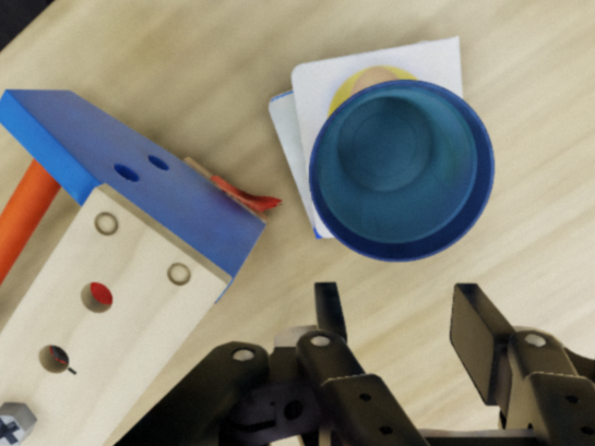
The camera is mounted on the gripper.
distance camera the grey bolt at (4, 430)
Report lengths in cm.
Close to 25.0 cm.

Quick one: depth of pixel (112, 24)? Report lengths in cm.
Its depth is about 31.6 cm.

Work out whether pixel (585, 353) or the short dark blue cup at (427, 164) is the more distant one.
That would be pixel (585, 353).

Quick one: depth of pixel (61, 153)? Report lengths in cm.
Roughly 23.3 cm.

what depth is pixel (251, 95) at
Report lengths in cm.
Looks like 31.9 cm.

